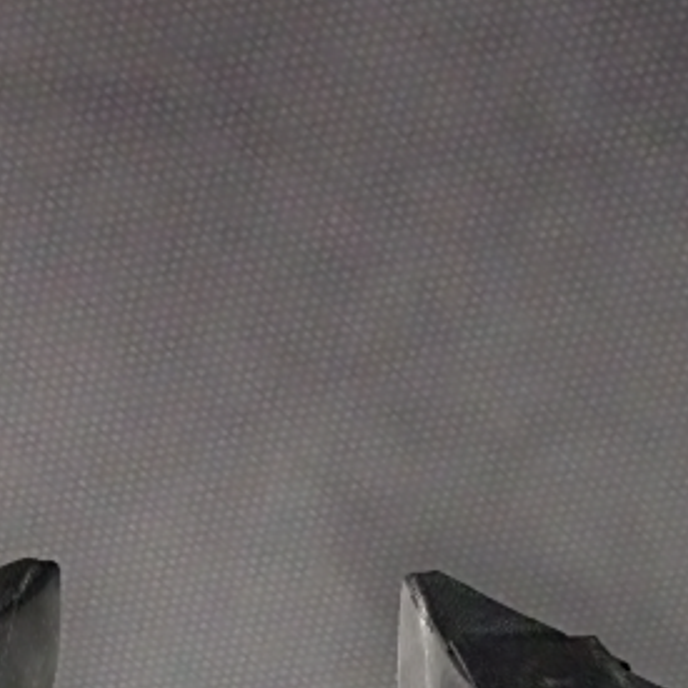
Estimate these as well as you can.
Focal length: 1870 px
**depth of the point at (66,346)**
0.191 meters.

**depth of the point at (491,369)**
0.191 meters.

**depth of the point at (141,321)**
0.190 meters.

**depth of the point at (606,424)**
0.194 meters.

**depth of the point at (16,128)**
0.181 meters.

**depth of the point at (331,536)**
0.200 meters.

